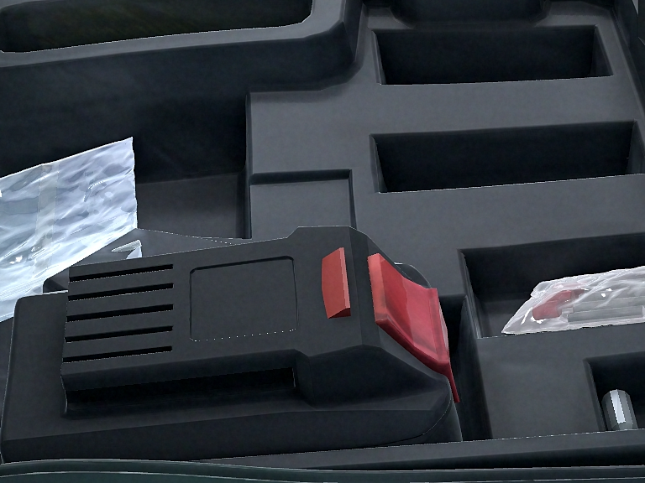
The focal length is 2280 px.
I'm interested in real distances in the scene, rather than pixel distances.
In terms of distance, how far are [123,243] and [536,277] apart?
0.107 metres

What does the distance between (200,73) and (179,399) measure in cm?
16.2

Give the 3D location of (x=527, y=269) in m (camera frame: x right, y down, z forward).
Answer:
(0.053, 0.007, 0.585)

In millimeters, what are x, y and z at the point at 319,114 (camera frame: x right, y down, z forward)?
(-1, -35, 636)

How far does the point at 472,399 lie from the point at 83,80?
0.545 feet

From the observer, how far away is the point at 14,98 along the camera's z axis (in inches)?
25.37

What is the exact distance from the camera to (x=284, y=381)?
1.659 ft

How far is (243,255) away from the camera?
21.01 inches

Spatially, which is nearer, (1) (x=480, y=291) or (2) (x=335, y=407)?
(2) (x=335, y=407)

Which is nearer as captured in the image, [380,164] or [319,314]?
[319,314]

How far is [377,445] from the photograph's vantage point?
49.6 cm

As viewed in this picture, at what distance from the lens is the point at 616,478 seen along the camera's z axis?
47.5 cm

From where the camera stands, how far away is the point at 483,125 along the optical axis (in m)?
0.631

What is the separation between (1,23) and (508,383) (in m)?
0.219

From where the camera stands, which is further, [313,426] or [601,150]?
[601,150]

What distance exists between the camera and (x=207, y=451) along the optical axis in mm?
496

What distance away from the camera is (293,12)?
67.8 cm
